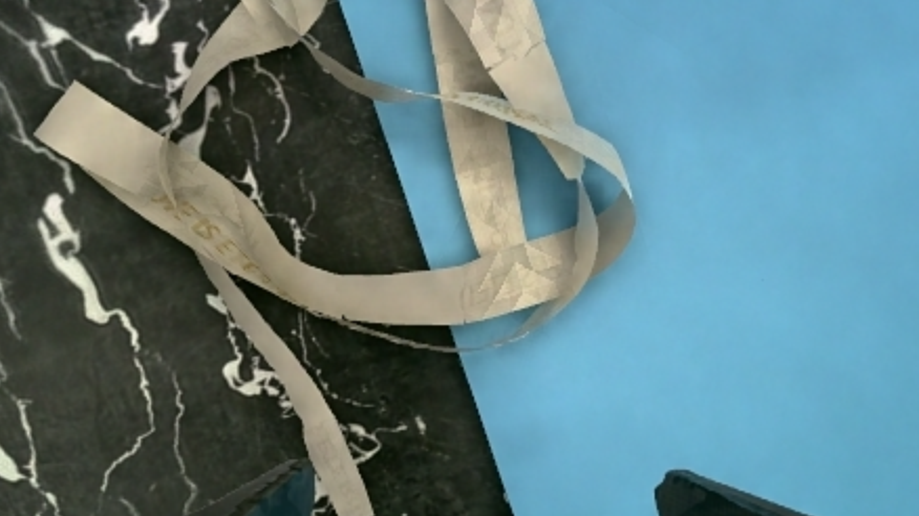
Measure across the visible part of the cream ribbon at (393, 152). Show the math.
True size ≈ 15.0 cm
Endpoints: (218, 291), (543, 35)
Size in the image = √((543 − 218)² + (291 − 35)²) = 414 px
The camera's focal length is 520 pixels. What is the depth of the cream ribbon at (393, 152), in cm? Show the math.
Depth = focal length × true size ÷ size in the image = 520 × 15.0 ÷ 414 = 18.8 cm
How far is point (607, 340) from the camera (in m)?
0.215
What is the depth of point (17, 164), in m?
0.202
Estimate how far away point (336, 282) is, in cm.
18.8
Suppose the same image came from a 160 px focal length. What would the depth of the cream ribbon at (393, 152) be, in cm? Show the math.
Depth = focal length × true size ÷ size in the image = 160 × 15.0 ÷ 414 = 5.8 cm
